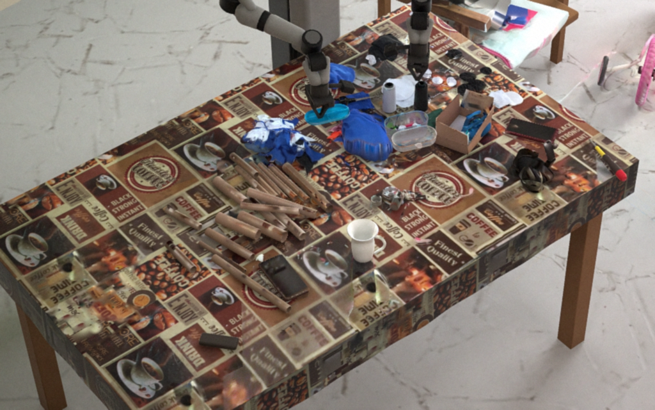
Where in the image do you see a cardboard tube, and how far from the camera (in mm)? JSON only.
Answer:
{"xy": [229, 270], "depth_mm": 4351}

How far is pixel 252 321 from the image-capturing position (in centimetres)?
423.1

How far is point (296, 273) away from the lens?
4346 millimetres

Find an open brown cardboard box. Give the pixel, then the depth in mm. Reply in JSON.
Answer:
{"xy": [458, 142], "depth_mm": 4706}

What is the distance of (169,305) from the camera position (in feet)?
14.053

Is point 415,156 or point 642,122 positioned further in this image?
point 642,122

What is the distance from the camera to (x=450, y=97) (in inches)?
194.18

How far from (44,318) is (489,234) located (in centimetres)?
134.1

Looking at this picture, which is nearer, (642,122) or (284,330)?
(284,330)

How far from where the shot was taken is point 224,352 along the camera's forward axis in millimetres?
4149

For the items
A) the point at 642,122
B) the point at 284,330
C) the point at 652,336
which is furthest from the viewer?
the point at 642,122

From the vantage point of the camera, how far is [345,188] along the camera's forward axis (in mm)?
4622

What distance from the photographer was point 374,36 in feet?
16.991

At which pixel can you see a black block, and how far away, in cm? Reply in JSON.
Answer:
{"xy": [205, 341], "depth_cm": 415.5}

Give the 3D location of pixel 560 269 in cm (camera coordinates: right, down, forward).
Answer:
(87.0, 24.1, 554.9)

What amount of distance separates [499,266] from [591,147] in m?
0.546

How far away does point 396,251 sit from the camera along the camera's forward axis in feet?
14.499

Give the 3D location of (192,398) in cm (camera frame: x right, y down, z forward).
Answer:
(-36.6, 52.5, 403.4)

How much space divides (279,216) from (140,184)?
47.9cm

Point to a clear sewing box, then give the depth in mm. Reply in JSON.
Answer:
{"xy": [417, 133], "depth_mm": 4749}

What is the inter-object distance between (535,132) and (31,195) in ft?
5.295
